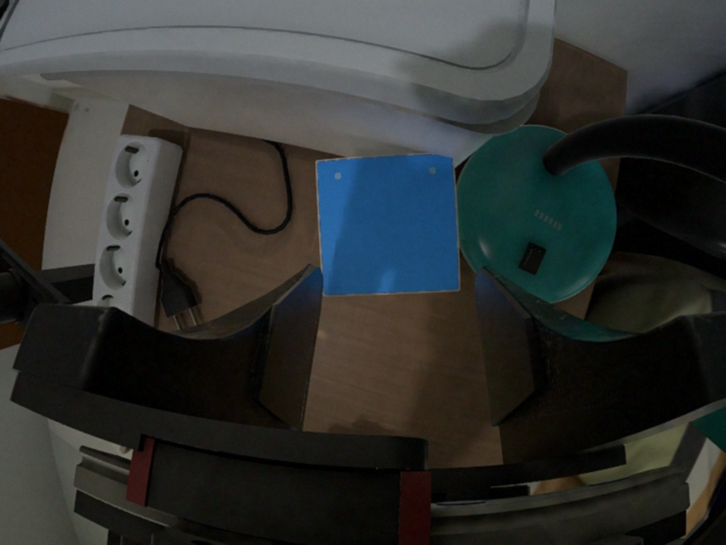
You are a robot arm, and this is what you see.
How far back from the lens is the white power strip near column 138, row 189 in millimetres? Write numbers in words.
Two hundred forty-three millimetres

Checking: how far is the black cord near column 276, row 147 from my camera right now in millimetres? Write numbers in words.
Two hundred sixty-two millimetres

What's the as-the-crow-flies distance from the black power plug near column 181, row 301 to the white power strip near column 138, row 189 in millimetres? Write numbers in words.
Ninety-nine millimetres

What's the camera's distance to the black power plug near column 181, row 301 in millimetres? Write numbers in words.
Two hundred seventy-three millimetres

